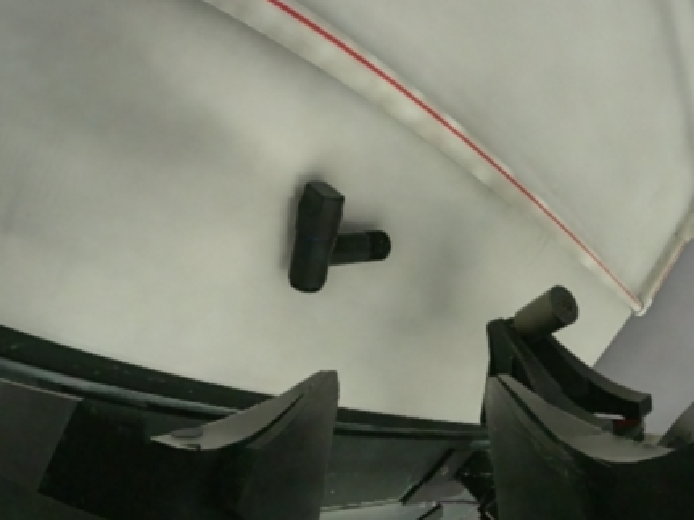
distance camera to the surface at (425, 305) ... 14.0 in
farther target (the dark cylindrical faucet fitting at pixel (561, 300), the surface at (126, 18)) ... the dark cylindrical faucet fitting at pixel (561, 300)
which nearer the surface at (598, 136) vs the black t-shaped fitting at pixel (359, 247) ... the black t-shaped fitting at pixel (359, 247)
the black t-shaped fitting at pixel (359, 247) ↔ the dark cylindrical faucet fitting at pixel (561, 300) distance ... 5.4 in
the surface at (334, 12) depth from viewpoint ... 7.9 in
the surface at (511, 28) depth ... 10.0 in
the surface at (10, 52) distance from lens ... 5.3 in
